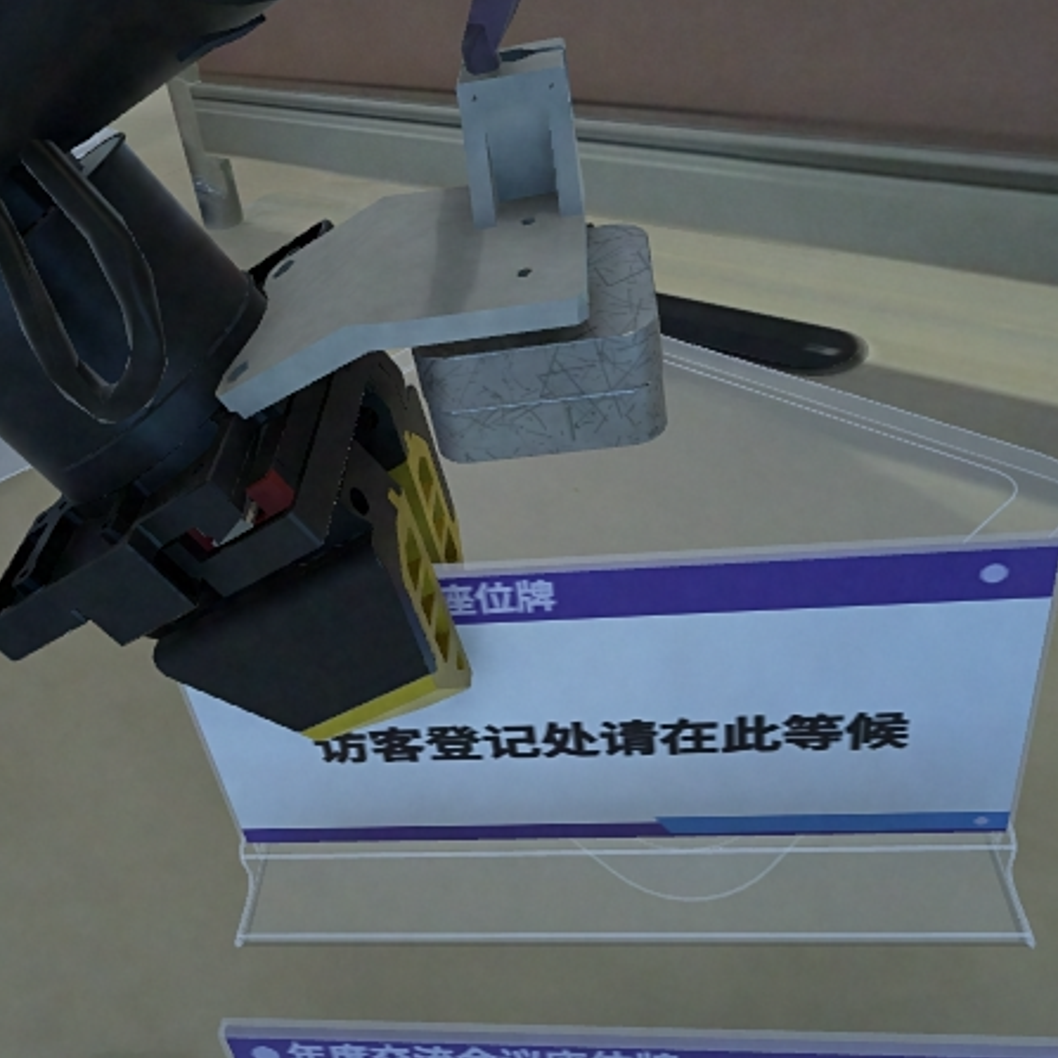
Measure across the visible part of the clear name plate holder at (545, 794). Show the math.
Actual span ≈ 20.3 cm
Opposite edges: (199, 737), (1031, 739)
Span in pixels = √((1031 - 199)² + (739 - 737)²) = 832 px
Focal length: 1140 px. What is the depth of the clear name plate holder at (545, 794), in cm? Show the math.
Distance from the camera = focal length · actual span / span in pixels = 1140 · 20.3 / 832 = 27.8 cm
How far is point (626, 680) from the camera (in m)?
0.27
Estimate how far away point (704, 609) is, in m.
0.26
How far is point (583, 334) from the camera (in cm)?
18.7
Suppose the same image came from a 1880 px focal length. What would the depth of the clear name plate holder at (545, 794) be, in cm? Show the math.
Distance from the camera = focal length · actual span / span in pixels = 1880 · 20.3 / 832 = 45.9 cm
